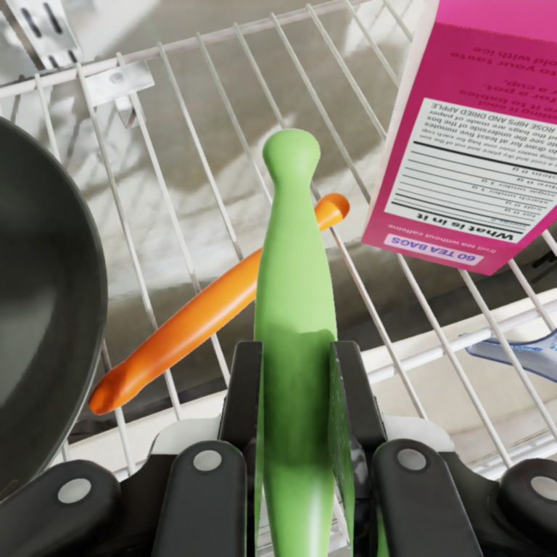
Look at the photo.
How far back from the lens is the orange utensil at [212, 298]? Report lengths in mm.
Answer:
200
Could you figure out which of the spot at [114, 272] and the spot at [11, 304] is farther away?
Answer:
spot at [114, 272]
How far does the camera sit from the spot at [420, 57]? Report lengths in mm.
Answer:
124
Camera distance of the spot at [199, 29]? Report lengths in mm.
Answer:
314
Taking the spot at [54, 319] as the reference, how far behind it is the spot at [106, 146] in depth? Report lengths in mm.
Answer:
174
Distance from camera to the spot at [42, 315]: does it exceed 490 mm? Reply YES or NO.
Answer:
NO.
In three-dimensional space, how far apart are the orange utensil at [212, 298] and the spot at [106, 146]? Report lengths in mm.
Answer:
247
